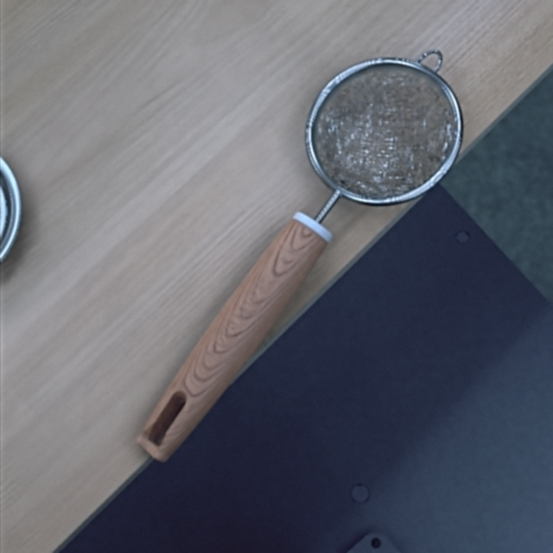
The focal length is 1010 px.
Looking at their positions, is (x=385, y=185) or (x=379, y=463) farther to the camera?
(x=379, y=463)

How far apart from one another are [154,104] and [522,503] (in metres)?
0.38

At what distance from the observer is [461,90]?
0.48 metres

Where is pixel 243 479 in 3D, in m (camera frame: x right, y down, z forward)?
(-0.022, 0.137, 0.679)

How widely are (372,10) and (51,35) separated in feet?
0.51

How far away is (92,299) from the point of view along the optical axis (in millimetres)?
453

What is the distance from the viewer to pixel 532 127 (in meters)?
1.18

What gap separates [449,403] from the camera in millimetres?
693

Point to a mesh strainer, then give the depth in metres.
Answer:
[251,299], 0.428 metres

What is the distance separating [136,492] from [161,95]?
0.31m

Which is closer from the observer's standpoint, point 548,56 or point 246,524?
point 548,56

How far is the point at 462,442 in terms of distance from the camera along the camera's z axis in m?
0.69

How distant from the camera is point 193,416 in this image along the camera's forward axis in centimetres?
42.6

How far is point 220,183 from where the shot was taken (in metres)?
0.47

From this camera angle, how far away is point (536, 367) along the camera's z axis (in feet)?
2.29

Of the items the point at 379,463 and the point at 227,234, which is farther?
the point at 379,463

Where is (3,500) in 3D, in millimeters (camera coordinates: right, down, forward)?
(-117, 96, 432)

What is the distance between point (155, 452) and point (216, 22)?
0.676ft
